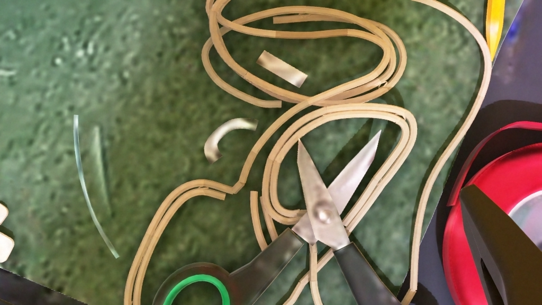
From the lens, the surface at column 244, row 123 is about 35.1 centimeters away.
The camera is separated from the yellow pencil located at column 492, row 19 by 35.3 centimeters.
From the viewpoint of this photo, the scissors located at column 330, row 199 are 34.0 centimeters away.
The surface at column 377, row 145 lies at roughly 34.4 centimeters from the camera.
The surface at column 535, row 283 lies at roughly 13.5 centimeters from the camera.
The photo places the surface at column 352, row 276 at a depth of 33.5 centimeters.
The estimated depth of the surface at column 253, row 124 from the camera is 35.2 centimeters.
